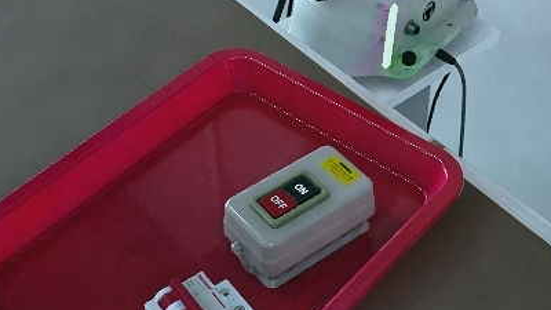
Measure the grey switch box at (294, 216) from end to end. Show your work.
Actual span ≈ 11.2 cm
Opposite edges: (235, 254), (364, 173)
Span in the image = √((364 - 235)² + (254 - 173)²) = 152 px
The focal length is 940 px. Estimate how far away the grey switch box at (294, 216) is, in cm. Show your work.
Depth = focal length × actual span / span in the image = 940 × 11.2 / 152 = 69.3 cm
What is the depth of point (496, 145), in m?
1.670
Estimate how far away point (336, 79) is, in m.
0.861
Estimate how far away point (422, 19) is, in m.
1.020
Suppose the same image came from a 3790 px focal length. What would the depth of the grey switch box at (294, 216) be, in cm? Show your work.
Depth = focal length × actual span / span in the image = 3790 × 11.2 / 152 = 279.3 cm
